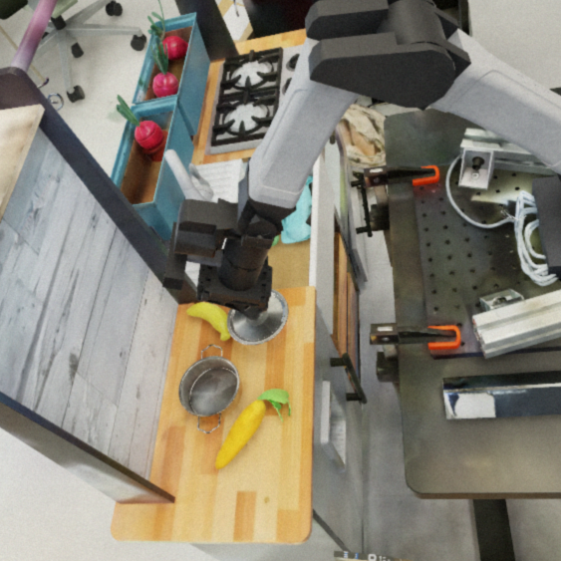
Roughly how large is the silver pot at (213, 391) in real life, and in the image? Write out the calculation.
Real size ≈ 9.8 cm
Opposite edges: (189, 412), (233, 363)
Size in the image = sqrt((233 - 189)^2 + (412 - 363)^2) = 66 px
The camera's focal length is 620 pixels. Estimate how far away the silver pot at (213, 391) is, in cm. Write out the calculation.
Distance = focal length * real size / size in the image = 620 * 9.8 / 66 = 92.1 cm
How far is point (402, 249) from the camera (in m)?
0.87
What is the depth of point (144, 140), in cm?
114.2
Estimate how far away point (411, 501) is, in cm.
134.4
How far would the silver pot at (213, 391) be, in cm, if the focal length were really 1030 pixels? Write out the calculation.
Distance = focal length * real size / size in the image = 1030 * 9.8 / 66 = 152.9 cm
